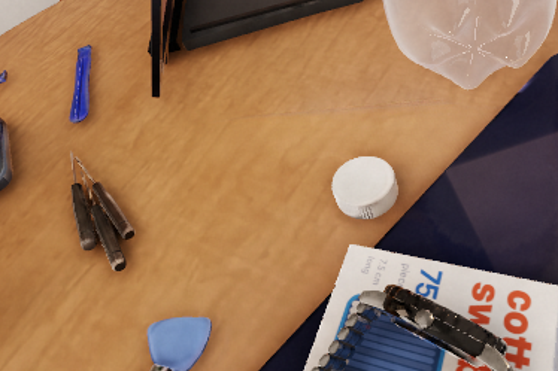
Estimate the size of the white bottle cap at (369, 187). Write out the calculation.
Actual span ≈ 3.1 cm
Edge pixels: (332, 187), (397, 187)
Span in pixels = 397 - 332 = 65 px
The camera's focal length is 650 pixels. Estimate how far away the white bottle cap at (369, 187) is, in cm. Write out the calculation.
Distance from the camera = focal length · actual span / span in pixels = 650 · 3.1 / 65 = 31.0 cm
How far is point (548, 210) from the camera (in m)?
0.272
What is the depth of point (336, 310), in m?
0.246
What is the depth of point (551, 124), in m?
0.304
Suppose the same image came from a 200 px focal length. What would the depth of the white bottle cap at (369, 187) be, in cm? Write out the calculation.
Distance from the camera = focal length · actual span / span in pixels = 200 · 3.1 / 65 = 9.5 cm
